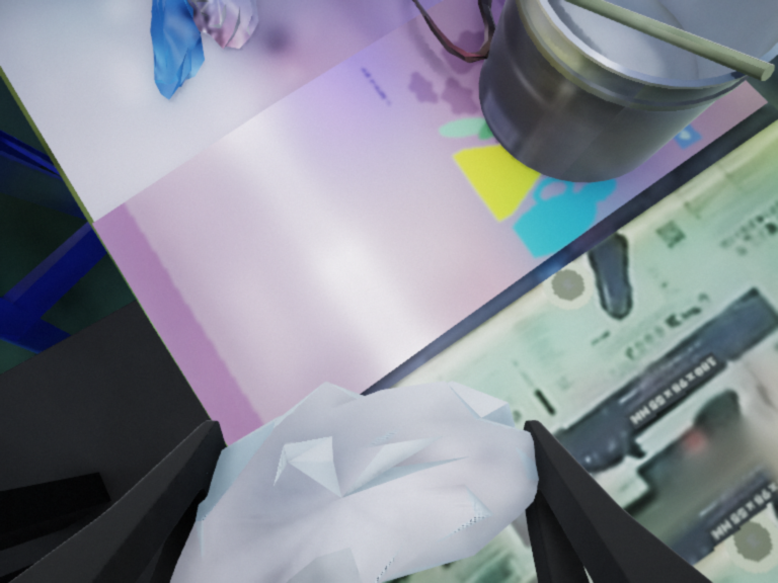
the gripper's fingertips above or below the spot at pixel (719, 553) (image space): above
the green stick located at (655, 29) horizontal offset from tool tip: 13.4 centimetres to the right
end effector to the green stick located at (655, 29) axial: 19.2 centimetres
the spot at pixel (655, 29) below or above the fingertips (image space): above
